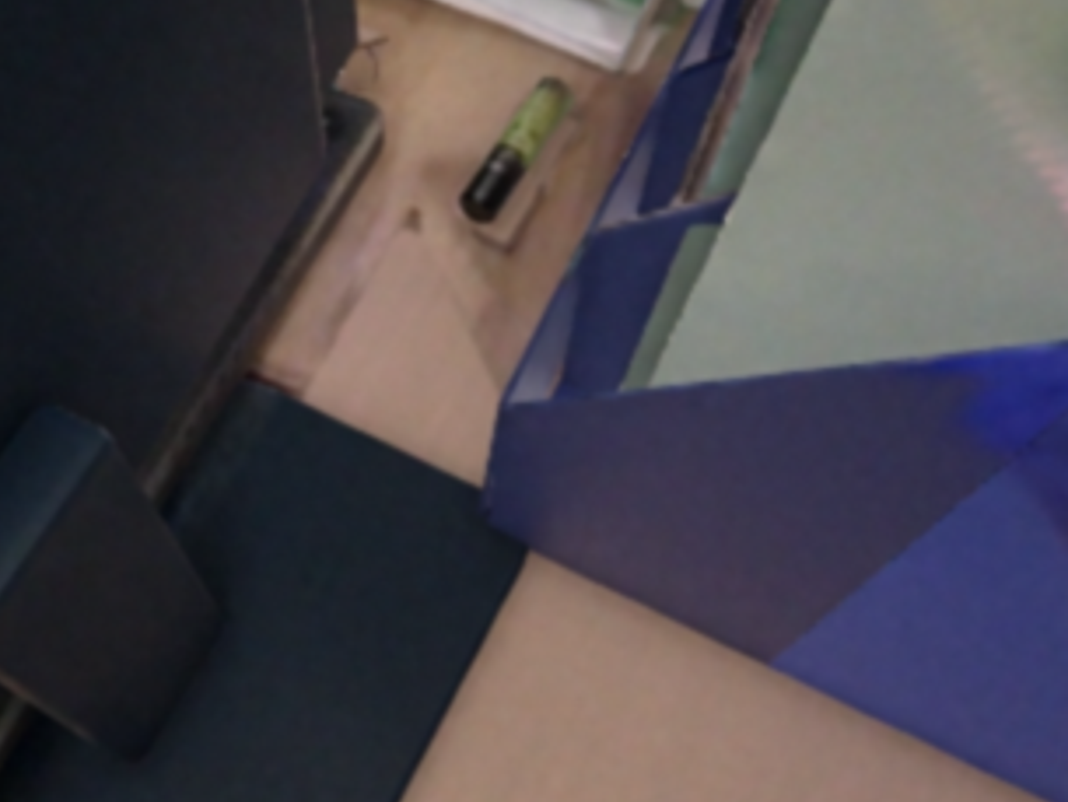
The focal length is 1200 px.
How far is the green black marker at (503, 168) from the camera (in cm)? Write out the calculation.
True size ≈ 6.1 cm
Edges: (469, 217), (540, 116)
Apparent size = √((540 - 469)² + (217 - 116)²) = 123 px
Depth = focal length × true size / apparent size = 1200 × 6.1 / 123 = 59.5 cm
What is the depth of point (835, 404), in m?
0.313
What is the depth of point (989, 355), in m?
0.272
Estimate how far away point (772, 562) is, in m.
0.403
